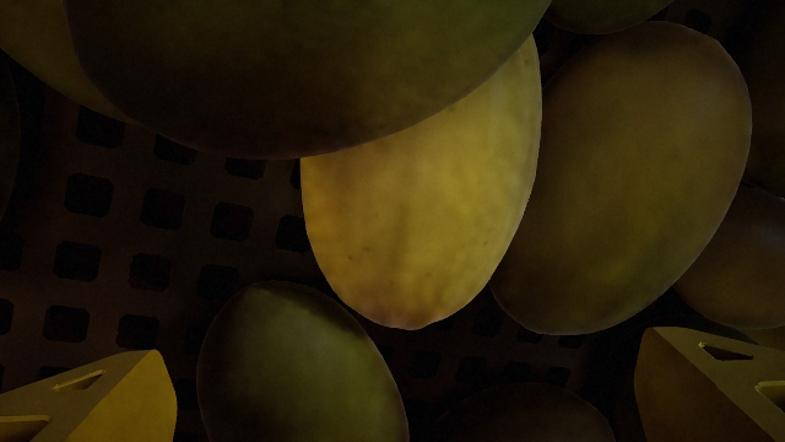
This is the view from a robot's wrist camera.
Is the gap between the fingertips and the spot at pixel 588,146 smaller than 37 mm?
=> no
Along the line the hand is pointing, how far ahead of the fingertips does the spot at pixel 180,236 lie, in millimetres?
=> 71
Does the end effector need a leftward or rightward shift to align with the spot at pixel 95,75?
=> left
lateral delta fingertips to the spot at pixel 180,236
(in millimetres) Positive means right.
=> -61
